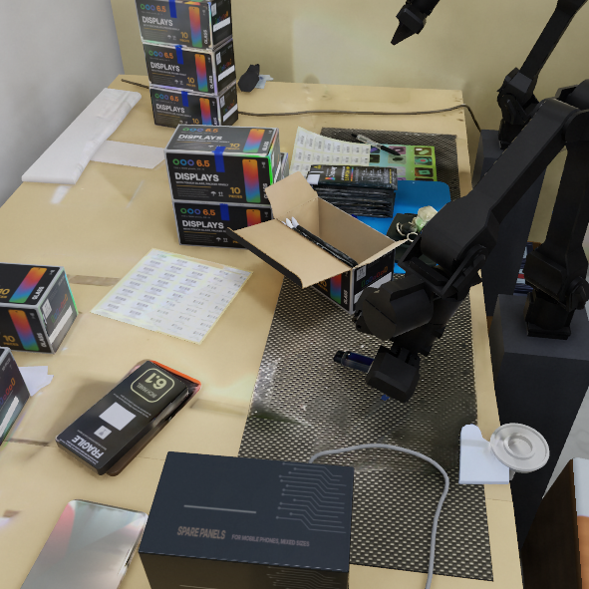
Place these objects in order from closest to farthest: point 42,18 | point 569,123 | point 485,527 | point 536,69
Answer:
point 569,123
point 485,527
point 536,69
point 42,18

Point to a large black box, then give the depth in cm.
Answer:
[265, 530], 57.0 cm

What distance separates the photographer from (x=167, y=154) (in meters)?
1.10

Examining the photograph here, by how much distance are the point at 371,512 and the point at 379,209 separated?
2.130ft

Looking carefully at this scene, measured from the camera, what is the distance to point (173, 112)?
5.160 ft

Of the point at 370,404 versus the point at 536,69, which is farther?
the point at 536,69

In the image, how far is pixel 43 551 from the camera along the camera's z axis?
0.76 metres

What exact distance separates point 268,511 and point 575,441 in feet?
4.80

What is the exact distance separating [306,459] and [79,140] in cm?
102.7

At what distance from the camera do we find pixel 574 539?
122.8cm

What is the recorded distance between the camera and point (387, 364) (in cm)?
81.5

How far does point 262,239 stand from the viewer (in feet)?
3.46

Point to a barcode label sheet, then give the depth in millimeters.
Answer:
[161,296], 1119 millimeters

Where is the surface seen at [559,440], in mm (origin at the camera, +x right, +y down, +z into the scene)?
(457, 251, 1116)

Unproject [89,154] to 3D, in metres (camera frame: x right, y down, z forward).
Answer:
(-0.466, -0.317, 1.487)

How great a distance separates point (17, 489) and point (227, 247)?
1.838 feet

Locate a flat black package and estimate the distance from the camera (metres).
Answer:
[147,407], 0.904 metres

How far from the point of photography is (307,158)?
4.799 ft

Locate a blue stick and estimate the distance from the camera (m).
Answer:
[347, 358], 0.945 m

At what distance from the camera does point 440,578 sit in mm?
736

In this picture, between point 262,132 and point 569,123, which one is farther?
point 262,132

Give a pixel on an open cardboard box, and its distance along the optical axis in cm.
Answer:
(321, 223), 119.6 cm
